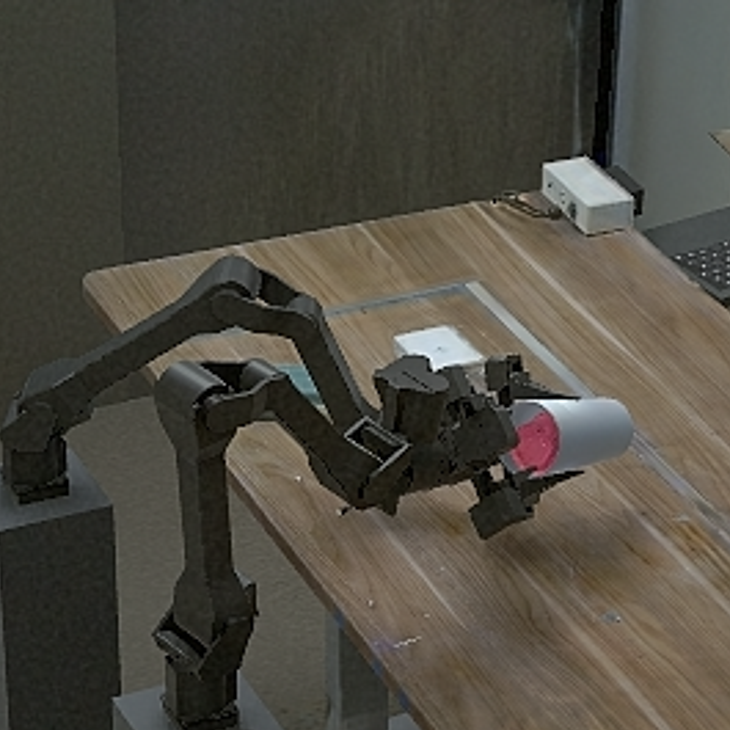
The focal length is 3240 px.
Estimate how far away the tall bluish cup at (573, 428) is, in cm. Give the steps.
Actual size ≈ 7.9 cm
Opposite edges: (566, 399), (583, 467)
Apparent size = √((583 − 566)² + (467 − 399)²) = 70 px
Distance = focal length × actual size / apparent size = 3240 × 7.9 / 70 = 365.7 cm
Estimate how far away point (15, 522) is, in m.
3.676
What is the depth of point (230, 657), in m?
3.301
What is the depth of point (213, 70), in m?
5.398
